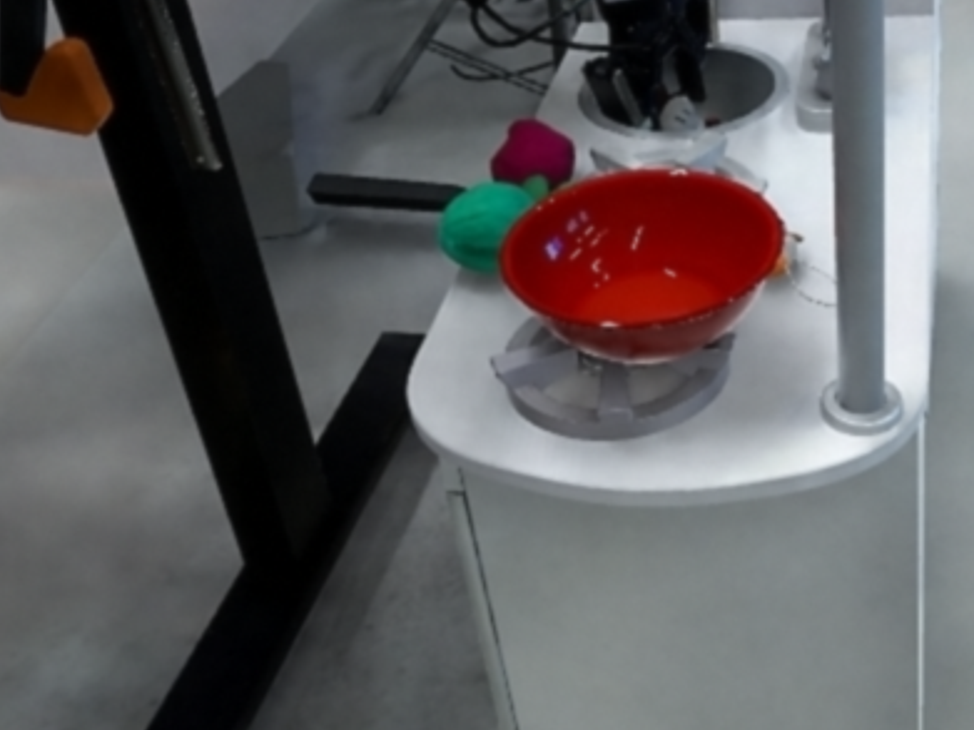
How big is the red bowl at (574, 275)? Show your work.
Actual size ≈ 15.2 cm
Opposite edges: (498, 266), (774, 266)
Size in the image = 774 - 498 = 276 px
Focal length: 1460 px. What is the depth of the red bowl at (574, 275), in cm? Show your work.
Depth = focal length × actual size / size in the image = 1460 × 15.2 / 276 = 80.4 cm
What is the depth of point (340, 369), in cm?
160.3
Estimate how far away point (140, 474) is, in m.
1.488
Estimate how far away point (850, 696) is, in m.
0.952
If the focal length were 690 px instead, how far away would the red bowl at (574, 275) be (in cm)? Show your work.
Depth = focal length × actual size / size in the image = 690 × 15.2 / 276 = 38.0 cm
